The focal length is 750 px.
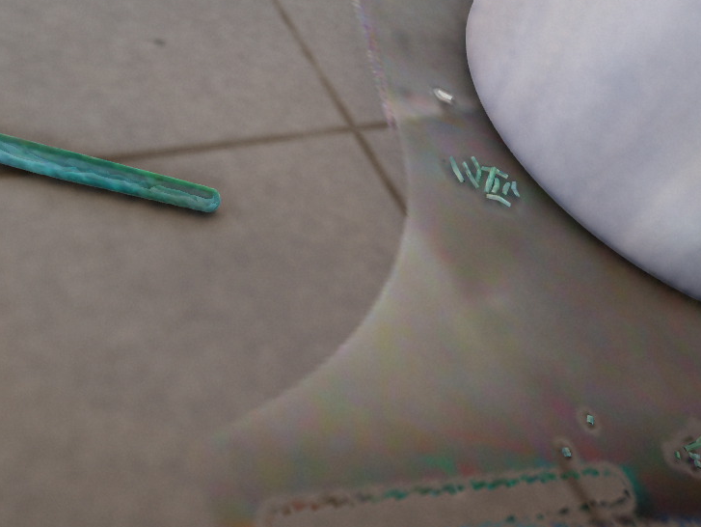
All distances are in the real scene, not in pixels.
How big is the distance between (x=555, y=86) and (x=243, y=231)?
88mm

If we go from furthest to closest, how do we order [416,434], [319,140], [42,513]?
[319,140] > [416,434] > [42,513]

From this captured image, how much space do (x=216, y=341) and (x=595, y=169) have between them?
105mm

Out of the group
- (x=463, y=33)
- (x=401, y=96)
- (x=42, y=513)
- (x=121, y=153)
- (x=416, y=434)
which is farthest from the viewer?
(x=463, y=33)

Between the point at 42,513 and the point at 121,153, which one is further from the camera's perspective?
the point at 121,153

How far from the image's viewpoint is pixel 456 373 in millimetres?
161

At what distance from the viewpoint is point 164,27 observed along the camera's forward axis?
202 mm

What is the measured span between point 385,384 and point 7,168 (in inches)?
3.63

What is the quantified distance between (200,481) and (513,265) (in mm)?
94

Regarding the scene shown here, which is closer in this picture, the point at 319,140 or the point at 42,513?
the point at 42,513

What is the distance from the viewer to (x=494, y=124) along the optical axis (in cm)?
21.6

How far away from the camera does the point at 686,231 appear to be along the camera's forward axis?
0.182 m

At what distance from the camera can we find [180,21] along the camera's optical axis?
20.6cm

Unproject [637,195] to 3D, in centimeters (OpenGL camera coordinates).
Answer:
(7.1, 1.7, -18.4)

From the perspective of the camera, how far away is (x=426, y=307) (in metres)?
0.169

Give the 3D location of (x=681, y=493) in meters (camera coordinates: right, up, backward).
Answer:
(0.070, -0.049, -0.159)

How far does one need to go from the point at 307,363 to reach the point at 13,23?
115 millimetres

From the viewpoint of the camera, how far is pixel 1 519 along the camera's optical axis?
0.118 meters

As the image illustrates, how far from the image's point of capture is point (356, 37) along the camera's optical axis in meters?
0.225

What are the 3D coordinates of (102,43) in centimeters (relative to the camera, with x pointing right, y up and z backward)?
(-6.3, 5.6, -19.1)

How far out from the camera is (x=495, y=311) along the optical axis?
0.574ft

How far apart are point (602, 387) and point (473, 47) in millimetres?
111

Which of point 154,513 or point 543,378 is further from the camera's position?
point 543,378
